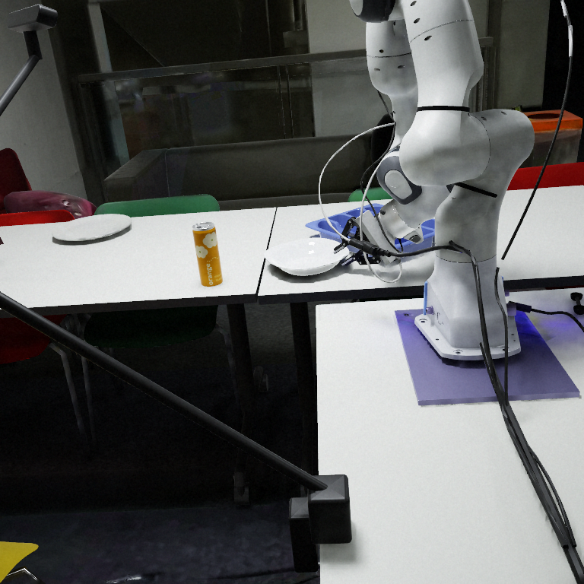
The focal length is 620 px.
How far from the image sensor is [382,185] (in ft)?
4.555

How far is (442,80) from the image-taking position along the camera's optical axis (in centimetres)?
101.7

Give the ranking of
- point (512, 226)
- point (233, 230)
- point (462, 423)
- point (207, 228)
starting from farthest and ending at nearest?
point (233, 230) → point (512, 226) → point (207, 228) → point (462, 423)

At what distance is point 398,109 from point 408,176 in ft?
1.359

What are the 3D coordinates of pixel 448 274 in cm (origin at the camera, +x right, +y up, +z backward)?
(28.1, 3.1, -112.3)

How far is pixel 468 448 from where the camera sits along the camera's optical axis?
89.8 cm

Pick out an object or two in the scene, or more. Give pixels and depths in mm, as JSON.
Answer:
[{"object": "white dish", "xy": [322, 259], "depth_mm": 1675}, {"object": "white round plate", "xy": [75, 228], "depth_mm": 2137}, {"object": "orange can", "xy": [209, 248], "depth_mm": 1536}]

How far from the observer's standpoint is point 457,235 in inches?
42.87

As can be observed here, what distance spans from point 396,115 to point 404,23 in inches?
9.84

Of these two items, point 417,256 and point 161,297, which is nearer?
point 161,297

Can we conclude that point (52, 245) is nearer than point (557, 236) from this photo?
No

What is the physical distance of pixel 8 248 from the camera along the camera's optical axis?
2.027 m

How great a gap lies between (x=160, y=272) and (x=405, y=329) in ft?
2.522

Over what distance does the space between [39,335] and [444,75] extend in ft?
5.199

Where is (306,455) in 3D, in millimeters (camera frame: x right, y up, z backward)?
(42, -494, -1881)

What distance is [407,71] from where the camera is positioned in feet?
4.069

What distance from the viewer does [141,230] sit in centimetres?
207.8

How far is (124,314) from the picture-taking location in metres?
2.171
